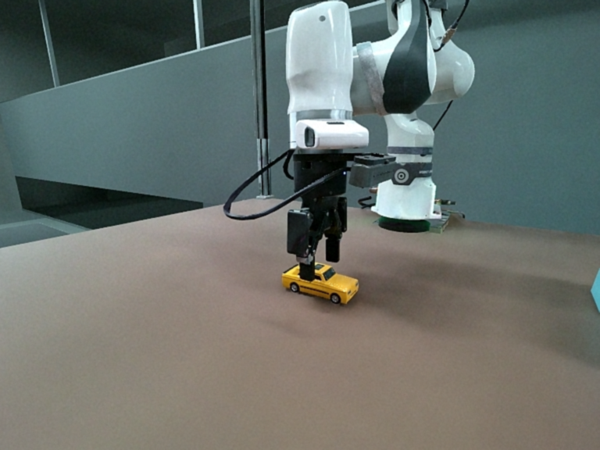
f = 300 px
1. Depth ordering question: the surface at (90, 443) in front of the surface at (259, 326) relative to the camera?
A: No
B: Yes
B
2. How much more depth does the surface at (413, 139) have than the surface at (299, 175)?
A: 19.9cm
B: 12.3cm
C: 32.4cm
C
3. From the camera, how far is the yellow toy car at (331, 283)?
A: 43.2cm
B: 23.8cm
A
4. Report the depth value at the surface at (56, 234).
A: 25.6cm
B: 50.5cm
C: 99.5cm
D: 195.9cm
C
5. quick q: the surface at (280, 218) under 43cm from the cam?
A: No
B: Yes
A
6. Depth to the surface at (387, 155), please.
A: 27.6cm
B: 41.8cm
C: 63.3cm
B
